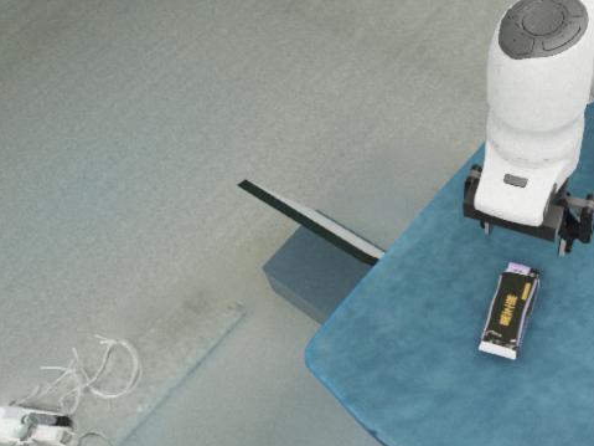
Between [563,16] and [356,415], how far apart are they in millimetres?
592

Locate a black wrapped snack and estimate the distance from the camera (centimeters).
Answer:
(521, 281), 95.4 centimeters

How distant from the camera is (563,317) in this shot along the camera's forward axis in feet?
3.123

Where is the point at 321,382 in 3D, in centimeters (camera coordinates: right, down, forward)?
(3.8, 21.8, 98.4)

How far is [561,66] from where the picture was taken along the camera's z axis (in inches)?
21.28

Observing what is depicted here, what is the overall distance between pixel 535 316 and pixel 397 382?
0.210 metres

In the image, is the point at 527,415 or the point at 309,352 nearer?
the point at 527,415

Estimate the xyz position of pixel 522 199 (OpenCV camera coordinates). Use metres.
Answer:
(0.210, -0.022, 0.637)

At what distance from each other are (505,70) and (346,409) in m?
0.550

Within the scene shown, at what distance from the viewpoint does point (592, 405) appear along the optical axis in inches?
34.66

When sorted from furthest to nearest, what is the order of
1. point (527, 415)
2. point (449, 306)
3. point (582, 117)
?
1. point (449, 306)
2. point (527, 415)
3. point (582, 117)

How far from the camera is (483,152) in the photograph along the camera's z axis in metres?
1.140

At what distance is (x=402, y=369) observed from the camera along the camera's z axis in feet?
3.163

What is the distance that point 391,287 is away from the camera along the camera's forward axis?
103.9 cm

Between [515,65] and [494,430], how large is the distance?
0.519 meters

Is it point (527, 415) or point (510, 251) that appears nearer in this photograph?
point (527, 415)

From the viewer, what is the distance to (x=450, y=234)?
106.6cm

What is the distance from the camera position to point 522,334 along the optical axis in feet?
3.029
